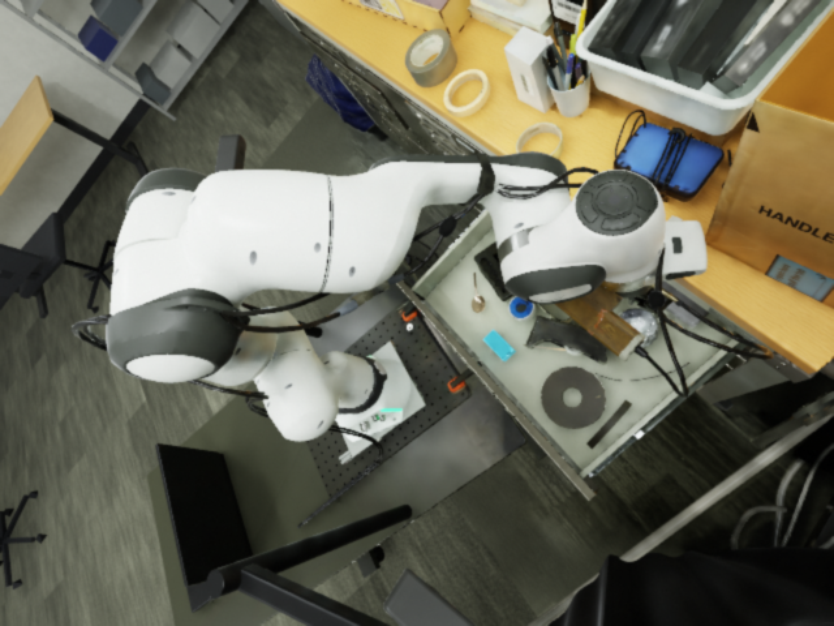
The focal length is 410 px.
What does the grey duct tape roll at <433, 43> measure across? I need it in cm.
The breadth of the grey duct tape roll at <433, 43> is about 11.1 centimetres.
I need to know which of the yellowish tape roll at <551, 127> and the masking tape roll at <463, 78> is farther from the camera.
As for the yellowish tape roll at <551, 127> and the masking tape roll at <463, 78>, the farther away is the masking tape roll.
